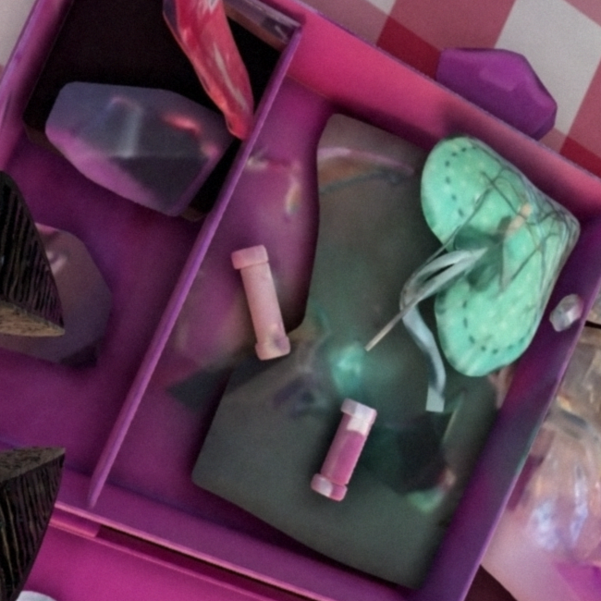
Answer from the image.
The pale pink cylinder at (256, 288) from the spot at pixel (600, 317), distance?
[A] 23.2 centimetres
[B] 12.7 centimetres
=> [B] 12.7 centimetres
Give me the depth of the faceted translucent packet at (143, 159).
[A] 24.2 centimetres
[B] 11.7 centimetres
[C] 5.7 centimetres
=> [A] 24.2 centimetres
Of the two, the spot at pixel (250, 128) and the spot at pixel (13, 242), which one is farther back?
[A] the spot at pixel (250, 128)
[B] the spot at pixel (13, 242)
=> [A] the spot at pixel (250, 128)
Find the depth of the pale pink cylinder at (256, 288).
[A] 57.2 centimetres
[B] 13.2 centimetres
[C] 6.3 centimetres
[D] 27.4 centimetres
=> [D] 27.4 centimetres
